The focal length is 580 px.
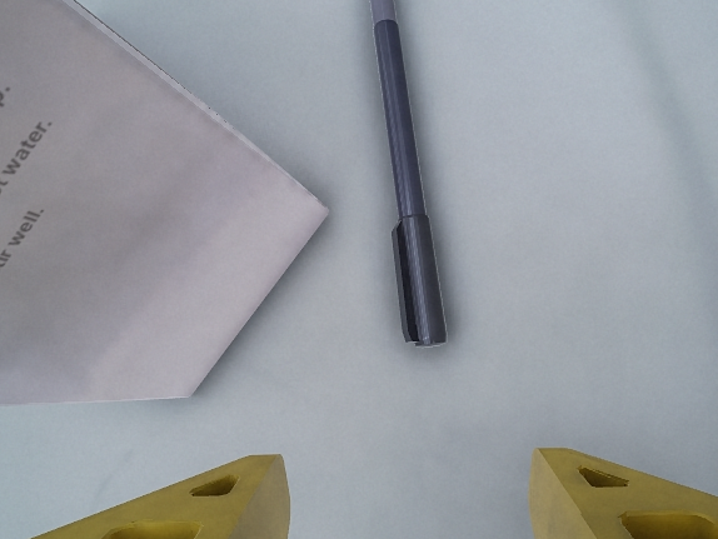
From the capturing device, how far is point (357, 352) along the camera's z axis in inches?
7.29

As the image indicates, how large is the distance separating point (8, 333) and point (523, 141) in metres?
0.145

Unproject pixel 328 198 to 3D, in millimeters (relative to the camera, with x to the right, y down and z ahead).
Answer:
(-10, -24, 196)

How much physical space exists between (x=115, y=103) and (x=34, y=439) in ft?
0.534

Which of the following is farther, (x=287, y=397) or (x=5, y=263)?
(x=287, y=397)

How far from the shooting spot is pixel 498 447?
169 millimetres

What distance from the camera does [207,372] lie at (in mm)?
195

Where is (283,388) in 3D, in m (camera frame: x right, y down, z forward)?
(-0.024, 0.039, 0.190)

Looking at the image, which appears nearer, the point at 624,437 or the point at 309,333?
the point at 624,437

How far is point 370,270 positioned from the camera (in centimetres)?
18.8

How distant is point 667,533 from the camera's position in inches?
2.74

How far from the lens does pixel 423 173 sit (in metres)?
0.188

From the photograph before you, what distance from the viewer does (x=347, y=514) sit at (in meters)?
0.179

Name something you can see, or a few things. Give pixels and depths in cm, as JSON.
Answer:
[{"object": "dark grey pen", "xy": [419, 315], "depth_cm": 17.0}]

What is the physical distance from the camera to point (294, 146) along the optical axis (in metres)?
0.202

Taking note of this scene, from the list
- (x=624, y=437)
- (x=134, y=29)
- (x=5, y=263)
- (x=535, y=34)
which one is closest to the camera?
(x=5, y=263)

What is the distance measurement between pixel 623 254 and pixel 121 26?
201 millimetres
